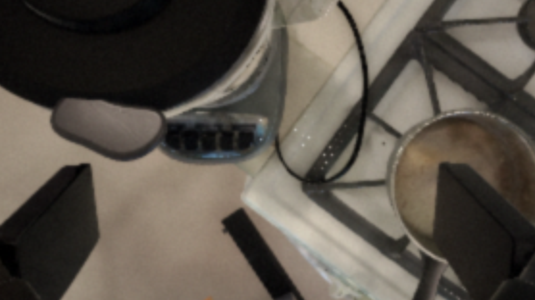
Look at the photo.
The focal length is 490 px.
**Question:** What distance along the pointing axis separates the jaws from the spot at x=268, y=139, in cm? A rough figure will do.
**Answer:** approximately 34 cm

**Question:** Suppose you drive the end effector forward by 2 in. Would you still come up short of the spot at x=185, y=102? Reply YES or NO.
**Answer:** YES

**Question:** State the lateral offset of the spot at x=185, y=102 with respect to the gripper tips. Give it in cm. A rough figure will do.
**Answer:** left: 3 cm

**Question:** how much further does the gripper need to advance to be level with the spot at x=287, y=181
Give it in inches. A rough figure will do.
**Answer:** approximately 16 in

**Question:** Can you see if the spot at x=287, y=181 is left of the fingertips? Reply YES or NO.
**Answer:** NO

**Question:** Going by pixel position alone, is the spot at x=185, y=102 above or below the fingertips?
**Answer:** above

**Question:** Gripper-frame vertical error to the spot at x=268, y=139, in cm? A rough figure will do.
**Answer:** down: 11 cm

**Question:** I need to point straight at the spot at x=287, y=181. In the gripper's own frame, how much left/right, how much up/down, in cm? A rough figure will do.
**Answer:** right: 3 cm, down: 18 cm

